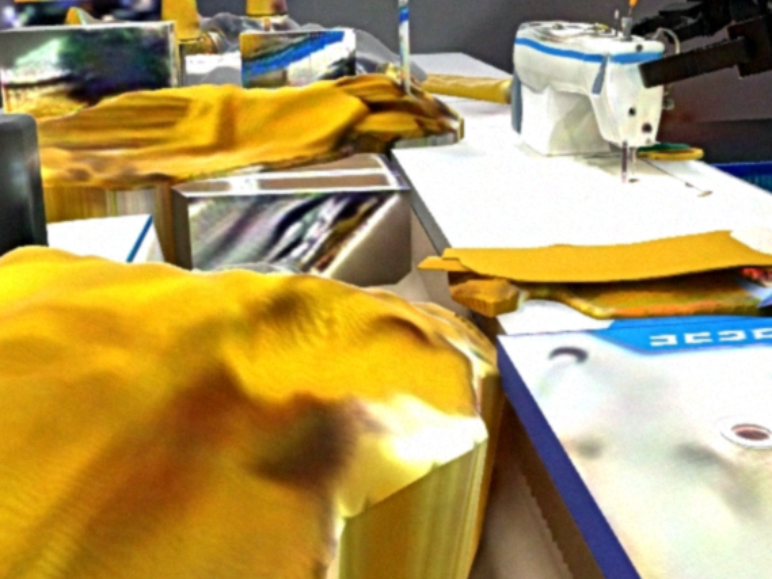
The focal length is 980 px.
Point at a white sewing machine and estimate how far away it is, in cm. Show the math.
Location: (573, 96)
Opposite edges: (574, 154), (601, 24)
Span in pixels = √((601 - 574)² + (154 - 24)²) = 133 px
Physical span ≈ 23.7 cm
Distance from the camera = focal length · physical span / span in pixels = 980 · 23.7 / 133 = 174.6 cm
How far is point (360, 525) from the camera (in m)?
0.616
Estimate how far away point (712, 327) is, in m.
0.896
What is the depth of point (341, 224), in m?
1.579
